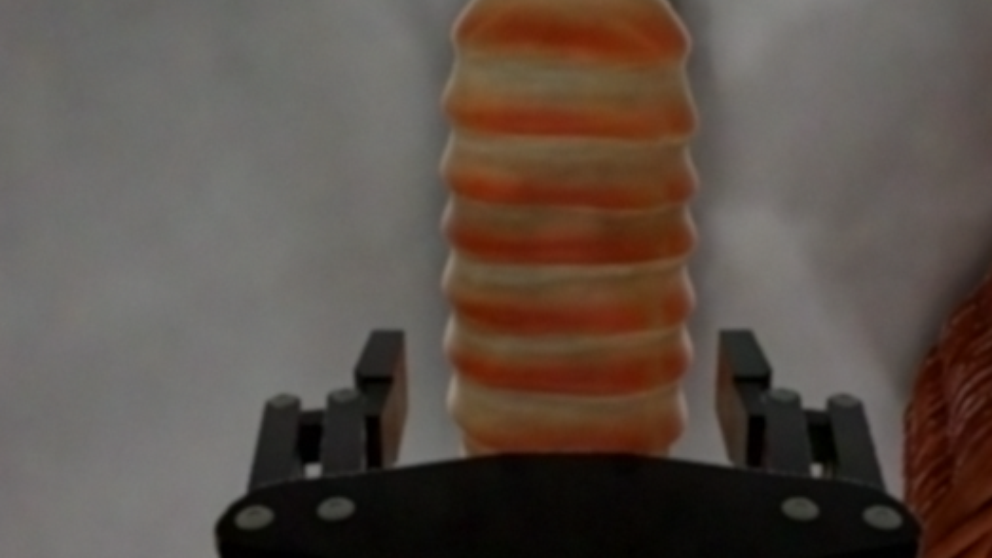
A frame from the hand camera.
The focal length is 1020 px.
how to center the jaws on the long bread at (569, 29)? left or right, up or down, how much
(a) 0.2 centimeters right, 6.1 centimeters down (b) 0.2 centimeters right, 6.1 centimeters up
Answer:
(b) 0.2 centimeters right, 6.1 centimeters up
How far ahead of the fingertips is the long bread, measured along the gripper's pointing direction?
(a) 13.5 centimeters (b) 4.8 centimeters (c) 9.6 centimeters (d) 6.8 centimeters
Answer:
(b) 4.8 centimeters
